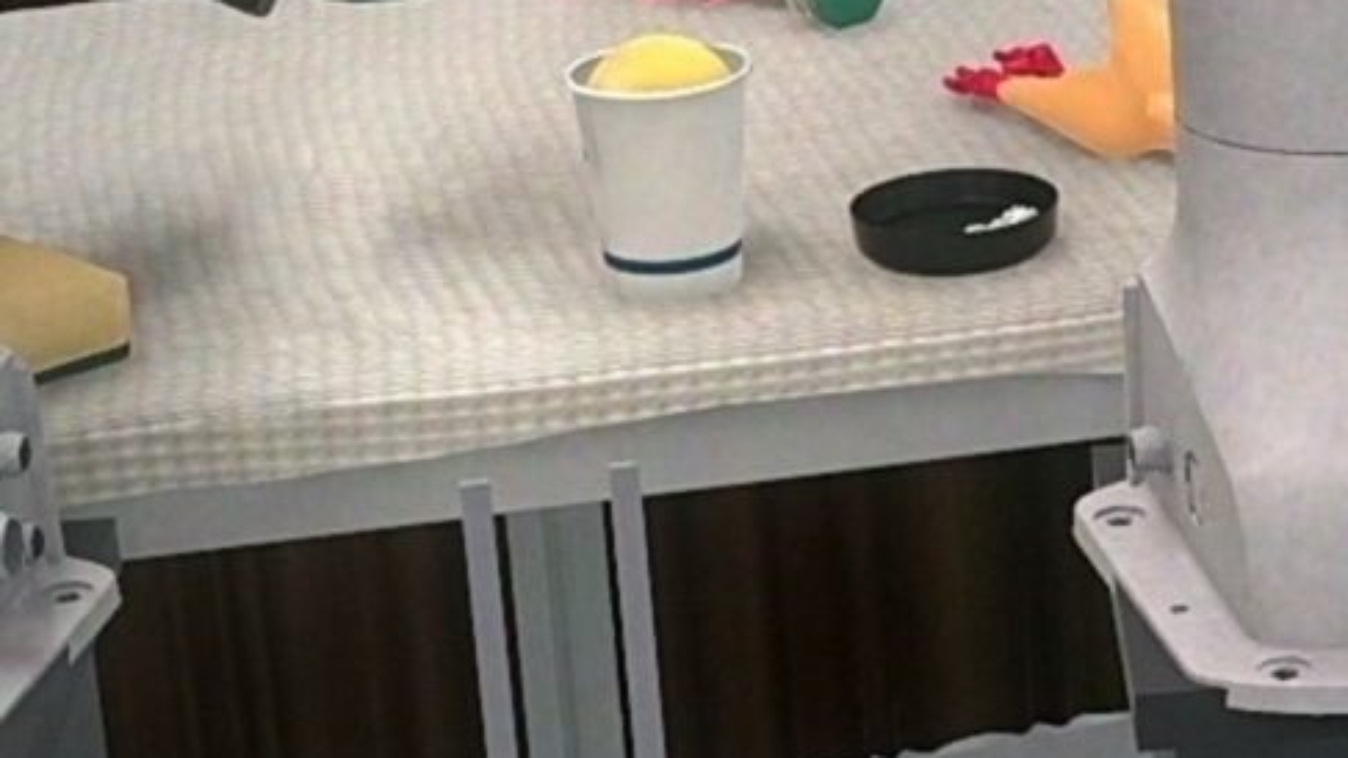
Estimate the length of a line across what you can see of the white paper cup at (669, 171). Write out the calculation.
Actual size ≈ 5.9 cm
Edge pixels: (589, 177), (744, 167)
Apparent size = √((744 − 589)² + (177 − 167)²) = 155 px
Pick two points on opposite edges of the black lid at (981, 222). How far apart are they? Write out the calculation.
Actual size ≈ 7.9 cm
Edge pixels: (852, 222), (1056, 222)
Apparent size = 1056 − 852 = 204 px
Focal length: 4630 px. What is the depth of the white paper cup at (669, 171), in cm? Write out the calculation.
Distance from the camera = focal length × actual size ÷ apparent size = 4630 × 5.9 ÷ 155 = 176.2 cm
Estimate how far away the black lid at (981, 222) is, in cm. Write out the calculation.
Distance from the camera = focal length × actual size ÷ apparent size = 4630 × 7.9 ÷ 204 = 179.3 cm
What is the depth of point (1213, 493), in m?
1.41
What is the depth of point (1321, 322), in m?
1.40
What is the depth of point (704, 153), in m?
1.76
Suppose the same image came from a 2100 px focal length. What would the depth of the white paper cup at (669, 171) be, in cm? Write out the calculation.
Distance from the camera = focal length × actual size ÷ apparent size = 2100 × 5.9 ÷ 155 = 79.9 cm
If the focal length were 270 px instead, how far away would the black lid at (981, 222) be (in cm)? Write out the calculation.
Distance from the camera = focal length × actual size ÷ apparent size = 270 × 7.9 ÷ 204 = 10.5 cm
